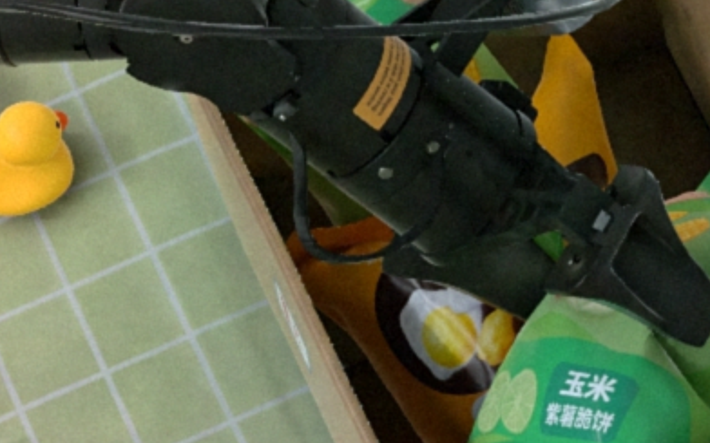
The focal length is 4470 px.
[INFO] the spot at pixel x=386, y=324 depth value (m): 1.78
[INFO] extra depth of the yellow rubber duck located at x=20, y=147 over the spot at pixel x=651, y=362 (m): 0.26
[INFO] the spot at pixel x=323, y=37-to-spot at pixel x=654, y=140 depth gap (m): 0.42
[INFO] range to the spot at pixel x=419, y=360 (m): 1.78
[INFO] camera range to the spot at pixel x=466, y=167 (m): 1.64
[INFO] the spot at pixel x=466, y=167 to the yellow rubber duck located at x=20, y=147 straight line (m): 0.34
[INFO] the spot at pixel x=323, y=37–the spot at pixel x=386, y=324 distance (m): 0.30
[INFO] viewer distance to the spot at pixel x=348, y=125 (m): 1.62
